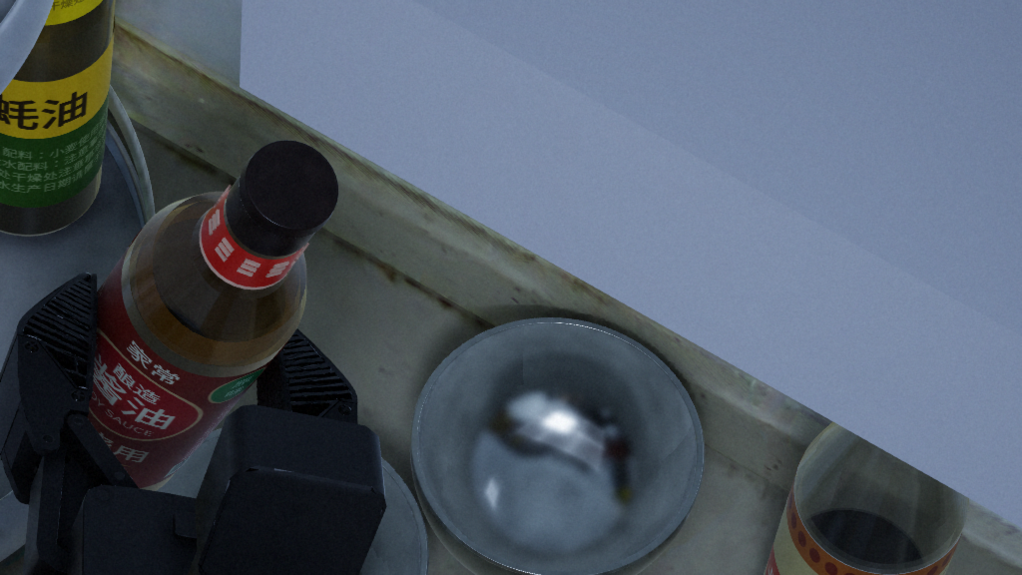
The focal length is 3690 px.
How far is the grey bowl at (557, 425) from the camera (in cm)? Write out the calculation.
Physical size ≈ 11.2 cm
Edges: (410, 446), (704, 446)
Size in the image = 704 − 410 = 294 px
Distance from the camera = focal length × physical size / size in the image = 3690 × 11.2 / 294 = 140.6 cm
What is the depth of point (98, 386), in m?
1.252
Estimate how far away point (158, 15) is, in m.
1.477
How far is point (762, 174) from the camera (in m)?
0.551
